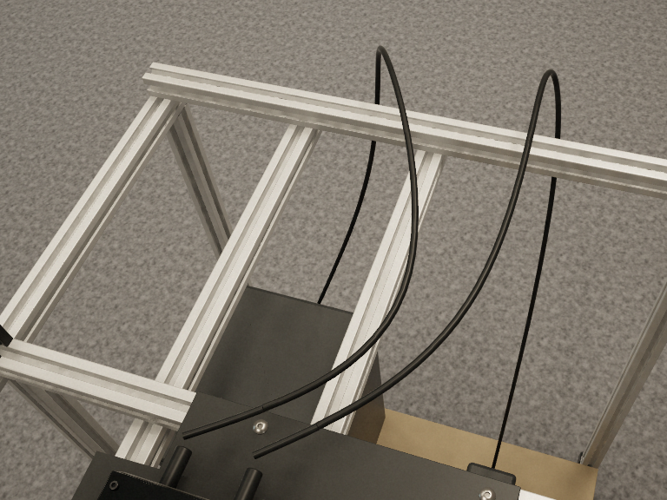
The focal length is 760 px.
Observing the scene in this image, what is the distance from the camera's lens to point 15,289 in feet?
4.25

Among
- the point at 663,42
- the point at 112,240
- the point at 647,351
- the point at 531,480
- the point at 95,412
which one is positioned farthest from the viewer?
the point at 663,42

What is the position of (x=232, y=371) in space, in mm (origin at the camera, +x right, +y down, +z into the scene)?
(-102, 123, 770)

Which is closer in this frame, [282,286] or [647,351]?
[647,351]

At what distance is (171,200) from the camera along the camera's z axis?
1371 mm

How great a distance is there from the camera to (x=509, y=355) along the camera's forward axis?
1.13 m

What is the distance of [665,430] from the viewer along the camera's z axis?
1.04m

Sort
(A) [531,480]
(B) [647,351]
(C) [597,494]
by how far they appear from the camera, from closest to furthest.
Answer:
(B) [647,351] < (A) [531,480] < (C) [597,494]

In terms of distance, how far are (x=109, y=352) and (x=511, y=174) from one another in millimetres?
737

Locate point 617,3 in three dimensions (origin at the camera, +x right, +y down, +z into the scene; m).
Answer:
(0.596, -0.516, 1.561)

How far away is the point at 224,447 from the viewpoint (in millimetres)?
429

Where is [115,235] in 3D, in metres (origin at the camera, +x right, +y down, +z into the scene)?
(-0.377, -0.025, 1.338)

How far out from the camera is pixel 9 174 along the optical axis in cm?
144.9

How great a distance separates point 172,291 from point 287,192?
2.384 ft

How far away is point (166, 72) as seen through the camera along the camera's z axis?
62.6 centimetres

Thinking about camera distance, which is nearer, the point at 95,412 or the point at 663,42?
the point at 95,412

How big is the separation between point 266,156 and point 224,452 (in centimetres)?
102.6

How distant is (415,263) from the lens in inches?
48.87

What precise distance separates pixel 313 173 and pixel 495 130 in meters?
0.84

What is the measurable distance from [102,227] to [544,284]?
2.627 ft

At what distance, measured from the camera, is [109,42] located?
5.392 ft

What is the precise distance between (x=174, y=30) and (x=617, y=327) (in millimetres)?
1100

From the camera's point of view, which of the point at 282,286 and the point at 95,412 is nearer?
the point at 95,412
